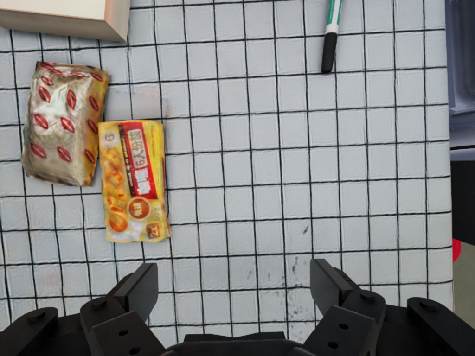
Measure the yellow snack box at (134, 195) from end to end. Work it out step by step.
Physical size: about 15.4 cm
Opposite edges: (129, 120), (138, 240)
Apparent size = sqrt((138 - 129)^2 + (240 - 120)^2) = 120 px
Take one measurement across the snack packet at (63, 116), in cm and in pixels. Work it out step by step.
Physical size: about 15.5 cm
Opposite edges: (53, 183), (72, 64)
Apparent size = sqrt((72 - 53)^2 + (183 - 64)^2) = 121 px
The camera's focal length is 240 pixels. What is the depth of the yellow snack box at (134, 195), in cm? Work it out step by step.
Depth = focal length * physical size / apparent size = 240 * 15.4 / 120 = 30.8 cm
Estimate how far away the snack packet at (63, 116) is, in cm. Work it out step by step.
Depth = focal length * physical size / apparent size = 240 * 15.5 / 121 = 30.7 cm
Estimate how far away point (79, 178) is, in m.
0.315
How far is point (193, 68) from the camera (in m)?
0.317
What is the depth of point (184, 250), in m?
0.330
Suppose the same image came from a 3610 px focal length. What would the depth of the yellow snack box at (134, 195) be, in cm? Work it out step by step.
Depth = focal length * physical size / apparent size = 3610 * 15.4 / 120 = 463.3 cm
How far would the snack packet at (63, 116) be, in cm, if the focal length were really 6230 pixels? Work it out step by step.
Depth = focal length * physical size / apparent size = 6230 * 15.5 / 121 = 798.1 cm
